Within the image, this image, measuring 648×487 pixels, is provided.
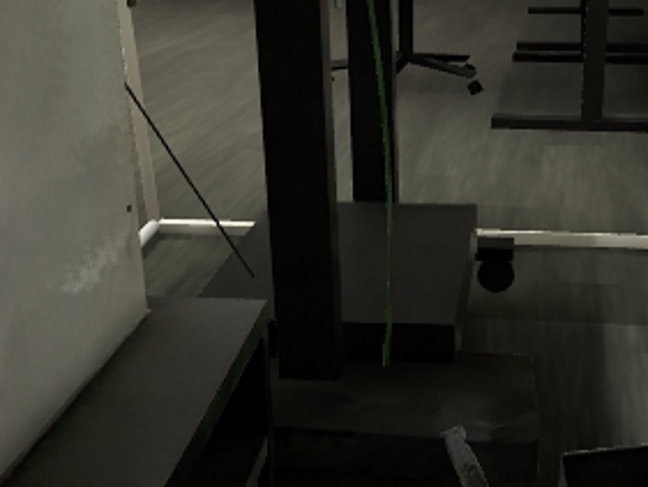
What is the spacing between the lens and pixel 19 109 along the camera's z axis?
679mm

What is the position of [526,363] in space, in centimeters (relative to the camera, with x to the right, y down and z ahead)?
(29.0, 17.2, 157.8)

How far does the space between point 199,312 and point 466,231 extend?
112.0 centimetres

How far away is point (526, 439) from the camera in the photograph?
1368mm

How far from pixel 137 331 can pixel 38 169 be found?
19.5 cm

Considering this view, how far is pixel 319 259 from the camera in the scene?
58.84 inches

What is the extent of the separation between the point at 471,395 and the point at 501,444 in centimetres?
13.1

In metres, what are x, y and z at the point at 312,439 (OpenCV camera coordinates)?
(-0.015, 0.250, 1.422)

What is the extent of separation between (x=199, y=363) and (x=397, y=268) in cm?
101.1

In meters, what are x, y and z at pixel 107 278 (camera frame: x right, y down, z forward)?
(-0.154, 0.025, 0.818)

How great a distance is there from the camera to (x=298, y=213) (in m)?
1.48

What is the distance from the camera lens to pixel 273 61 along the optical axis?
1.42 m

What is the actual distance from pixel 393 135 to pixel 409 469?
85.9 cm

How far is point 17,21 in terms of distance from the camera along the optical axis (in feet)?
2.21

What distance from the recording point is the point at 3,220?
663 millimetres

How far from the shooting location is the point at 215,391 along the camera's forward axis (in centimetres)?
75.9

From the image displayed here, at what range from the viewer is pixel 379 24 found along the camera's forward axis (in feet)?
6.72

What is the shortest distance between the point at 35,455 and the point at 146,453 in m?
0.07
